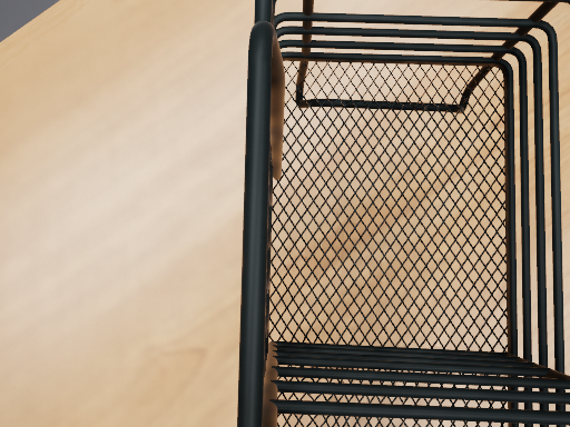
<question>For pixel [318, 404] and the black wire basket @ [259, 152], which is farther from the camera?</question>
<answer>pixel [318, 404]</answer>
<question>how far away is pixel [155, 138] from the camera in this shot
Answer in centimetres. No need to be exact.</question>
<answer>around 28 cm</answer>
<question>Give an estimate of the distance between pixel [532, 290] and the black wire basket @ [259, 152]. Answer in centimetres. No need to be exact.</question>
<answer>around 24 cm</answer>
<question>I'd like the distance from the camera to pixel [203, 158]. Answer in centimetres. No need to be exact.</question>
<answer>around 27 cm</answer>
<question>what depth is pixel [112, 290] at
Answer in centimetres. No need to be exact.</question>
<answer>around 27 cm</answer>
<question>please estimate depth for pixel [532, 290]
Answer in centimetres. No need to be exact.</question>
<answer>around 26 cm</answer>
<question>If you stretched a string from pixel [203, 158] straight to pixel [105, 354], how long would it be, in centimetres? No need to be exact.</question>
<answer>around 10 cm</answer>
